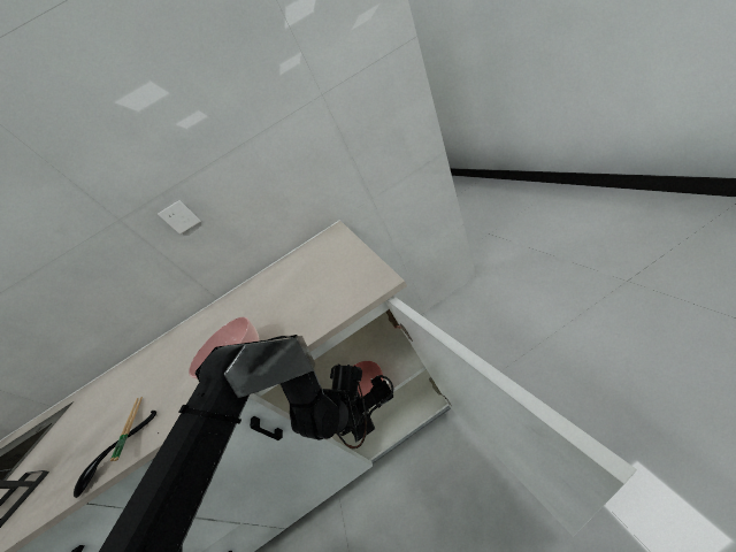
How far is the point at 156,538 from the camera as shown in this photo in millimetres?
188

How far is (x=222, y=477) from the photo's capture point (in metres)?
0.575

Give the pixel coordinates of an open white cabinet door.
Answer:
[529, 427]

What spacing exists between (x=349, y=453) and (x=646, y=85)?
85.07 inches

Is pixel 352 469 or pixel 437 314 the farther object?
pixel 437 314

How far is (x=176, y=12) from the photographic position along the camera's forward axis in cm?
58.0

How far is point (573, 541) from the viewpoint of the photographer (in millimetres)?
601

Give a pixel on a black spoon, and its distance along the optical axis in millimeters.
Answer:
[84, 480], 442 millimeters

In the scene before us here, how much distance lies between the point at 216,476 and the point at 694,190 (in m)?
2.390

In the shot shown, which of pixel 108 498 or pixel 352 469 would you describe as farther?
pixel 352 469

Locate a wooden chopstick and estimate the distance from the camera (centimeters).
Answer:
[117,446], 45.5 centimeters

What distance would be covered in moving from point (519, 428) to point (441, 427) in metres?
0.740

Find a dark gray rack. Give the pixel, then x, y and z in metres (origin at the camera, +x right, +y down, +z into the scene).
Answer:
(32, 487), at (-0.811, 0.510, 0.531)

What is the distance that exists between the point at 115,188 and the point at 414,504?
4.798ft

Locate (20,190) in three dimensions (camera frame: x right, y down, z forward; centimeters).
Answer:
(-98.7, -24.3, 62.3)

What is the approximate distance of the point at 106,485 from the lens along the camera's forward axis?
44.0 cm

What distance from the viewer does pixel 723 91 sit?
935 mm

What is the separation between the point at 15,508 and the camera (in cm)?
50.5

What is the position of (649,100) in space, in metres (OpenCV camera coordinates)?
(1.435, -0.895, 1.120)

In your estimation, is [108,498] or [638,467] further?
[638,467]

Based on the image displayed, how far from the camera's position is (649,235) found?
1.113 metres
